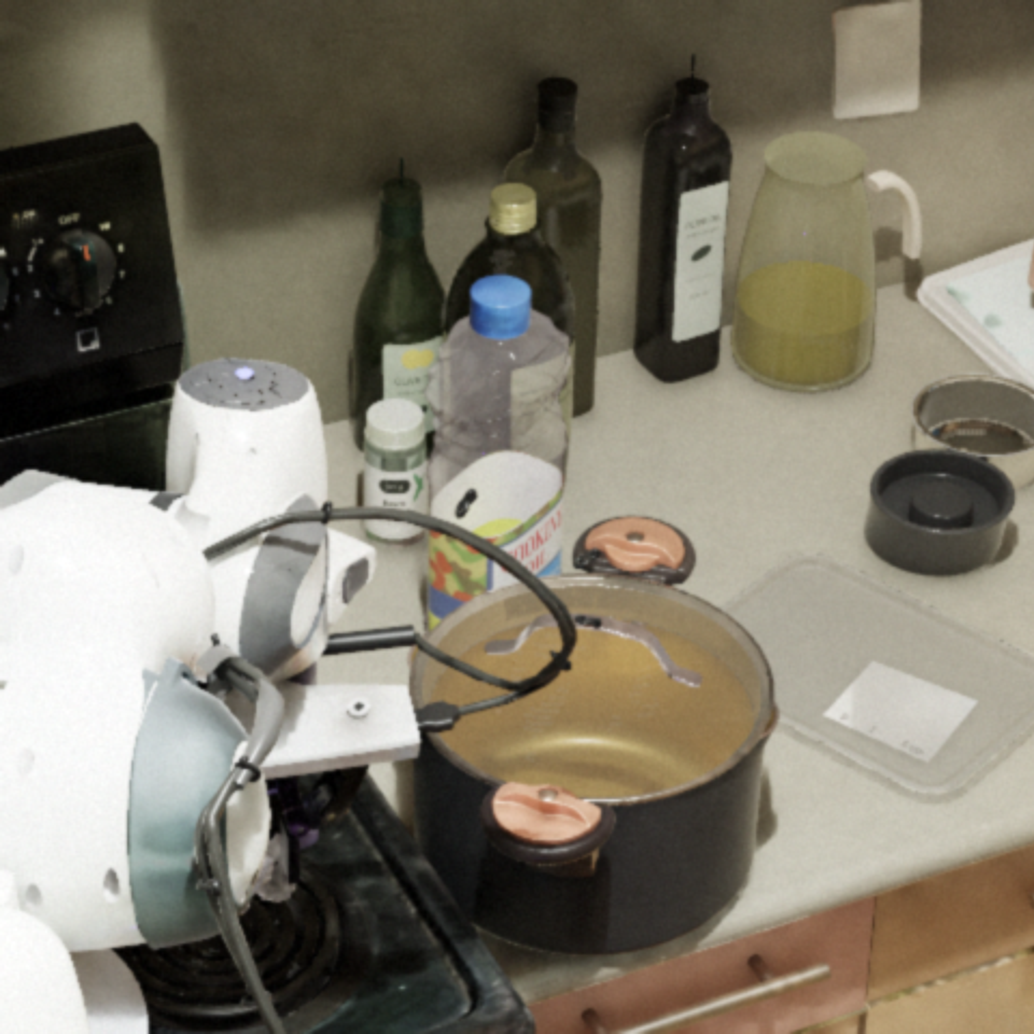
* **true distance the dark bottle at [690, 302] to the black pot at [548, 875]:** 0.66 m
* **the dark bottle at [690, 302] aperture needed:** 0.07 m
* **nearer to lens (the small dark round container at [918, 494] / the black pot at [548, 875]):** the black pot
